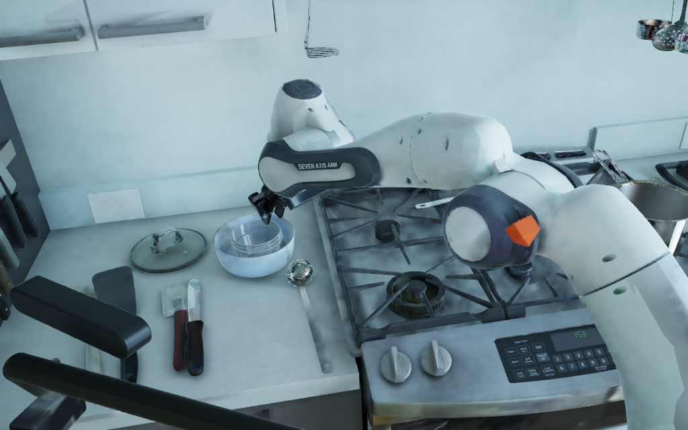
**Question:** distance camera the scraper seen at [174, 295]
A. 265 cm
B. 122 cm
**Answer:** B

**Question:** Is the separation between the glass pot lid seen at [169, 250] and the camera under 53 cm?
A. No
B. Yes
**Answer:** A

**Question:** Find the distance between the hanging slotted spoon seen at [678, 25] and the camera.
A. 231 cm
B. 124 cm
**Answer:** B

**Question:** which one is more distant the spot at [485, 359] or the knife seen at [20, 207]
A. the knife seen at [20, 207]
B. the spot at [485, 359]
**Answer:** A

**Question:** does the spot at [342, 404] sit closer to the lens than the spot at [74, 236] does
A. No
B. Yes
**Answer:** B

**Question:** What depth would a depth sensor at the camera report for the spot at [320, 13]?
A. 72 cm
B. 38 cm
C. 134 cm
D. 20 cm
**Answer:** C

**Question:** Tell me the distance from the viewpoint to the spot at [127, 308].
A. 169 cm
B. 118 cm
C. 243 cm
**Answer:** B

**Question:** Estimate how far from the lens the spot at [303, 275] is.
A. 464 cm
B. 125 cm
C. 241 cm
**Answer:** B

